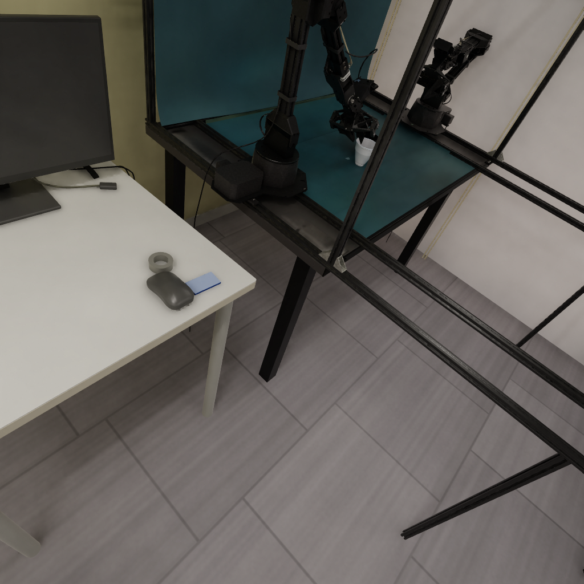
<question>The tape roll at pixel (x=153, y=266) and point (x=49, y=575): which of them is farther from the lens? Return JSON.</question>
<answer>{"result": "point (x=49, y=575)"}</answer>
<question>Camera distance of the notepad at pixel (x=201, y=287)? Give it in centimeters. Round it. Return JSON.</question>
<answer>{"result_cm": 84}</answer>
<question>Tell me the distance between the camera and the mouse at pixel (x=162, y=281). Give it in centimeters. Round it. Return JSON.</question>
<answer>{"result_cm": 79}</answer>
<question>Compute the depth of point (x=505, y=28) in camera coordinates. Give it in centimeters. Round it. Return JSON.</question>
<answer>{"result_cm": 161}</answer>
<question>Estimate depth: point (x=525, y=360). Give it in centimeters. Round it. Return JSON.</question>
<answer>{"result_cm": 88}</answer>
